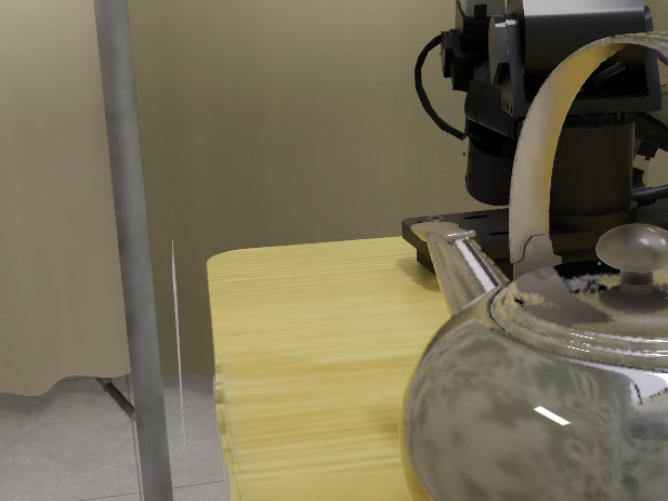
Seen from the camera, the spot at pixel (617, 201) lies further off than the spot at pixel (495, 348) by about 317 mm.
Measured from the camera, the spot at pixel (462, 87) is 873 mm away.
The spot at pixel (644, 324) lies at roughly 250 mm from the camera.
Along the camera's viewing axis, the spot at pixel (601, 73) is 568 mm out.
Relative to the camera, the spot at pixel (664, 60) sits at a depth of 593 mm.
